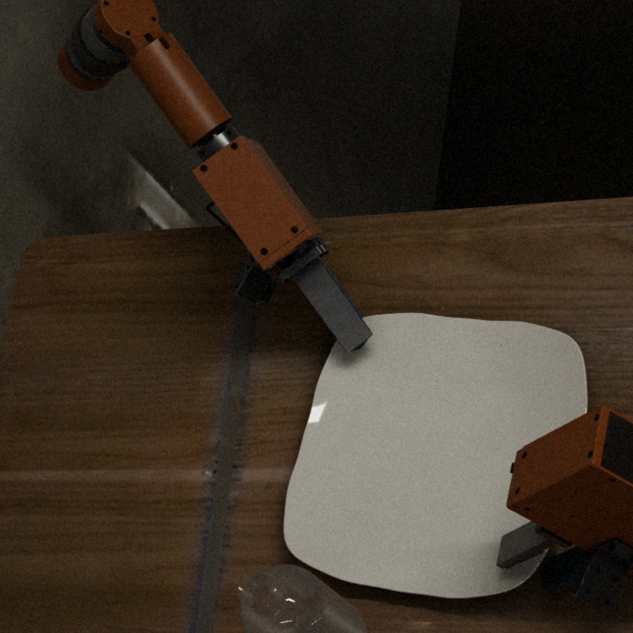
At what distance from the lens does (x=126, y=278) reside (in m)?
1.568

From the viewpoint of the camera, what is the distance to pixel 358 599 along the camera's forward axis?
1.358m

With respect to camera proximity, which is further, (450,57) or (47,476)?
(450,57)

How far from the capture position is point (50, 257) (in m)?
1.610

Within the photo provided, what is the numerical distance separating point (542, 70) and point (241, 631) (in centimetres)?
135.9

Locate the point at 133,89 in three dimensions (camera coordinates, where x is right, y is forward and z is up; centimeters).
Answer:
(-17.5, 181.0, 21.7)

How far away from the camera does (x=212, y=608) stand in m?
1.402

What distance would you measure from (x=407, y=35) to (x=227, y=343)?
106.6 centimetres

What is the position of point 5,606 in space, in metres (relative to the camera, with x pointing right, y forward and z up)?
(-0.243, 1.475, -0.227)

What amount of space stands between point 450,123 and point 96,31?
1.223 meters

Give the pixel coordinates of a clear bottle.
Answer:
(268, 601)

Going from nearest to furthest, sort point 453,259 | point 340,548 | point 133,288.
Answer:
1. point 340,548
2. point 453,259
3. point 133,288

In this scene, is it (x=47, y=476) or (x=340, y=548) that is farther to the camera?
(x=47, y=476)

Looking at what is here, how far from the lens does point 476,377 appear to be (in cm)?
138.5

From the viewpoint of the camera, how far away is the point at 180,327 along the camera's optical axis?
5.001ft

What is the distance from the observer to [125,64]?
4.724ft

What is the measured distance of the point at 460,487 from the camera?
1353mm

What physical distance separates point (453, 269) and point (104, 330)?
303 millimetres
